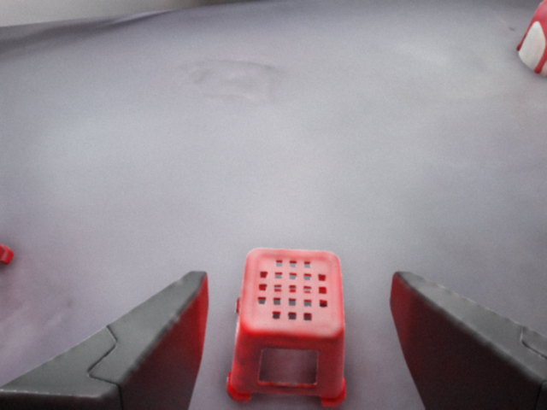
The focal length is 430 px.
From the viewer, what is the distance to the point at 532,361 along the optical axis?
0.206 feet

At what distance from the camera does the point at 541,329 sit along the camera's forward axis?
0.516 feet

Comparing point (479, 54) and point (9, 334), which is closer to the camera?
point (9, 334)

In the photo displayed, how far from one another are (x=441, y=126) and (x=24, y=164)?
21.9 centimetres

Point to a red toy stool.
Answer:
(247,338)

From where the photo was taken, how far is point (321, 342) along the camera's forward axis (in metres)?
0.114

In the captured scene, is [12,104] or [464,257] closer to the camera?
[464,257]

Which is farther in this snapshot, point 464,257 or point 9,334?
point 464,257

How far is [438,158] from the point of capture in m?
0.220

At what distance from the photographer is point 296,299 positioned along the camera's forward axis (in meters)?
0.120

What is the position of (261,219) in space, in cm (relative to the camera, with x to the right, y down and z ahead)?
(-0.5, 0.7, 19.0)

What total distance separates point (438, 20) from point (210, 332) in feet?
0.963

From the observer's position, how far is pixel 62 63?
275 mm

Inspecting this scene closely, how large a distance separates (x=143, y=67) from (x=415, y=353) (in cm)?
24.6

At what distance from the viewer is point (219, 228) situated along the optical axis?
0.186 m

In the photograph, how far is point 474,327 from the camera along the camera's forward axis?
7.4 centimetres

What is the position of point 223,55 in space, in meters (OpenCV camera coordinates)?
(-0.033, -0.099, 0.285)

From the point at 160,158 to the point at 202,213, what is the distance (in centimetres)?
4.5
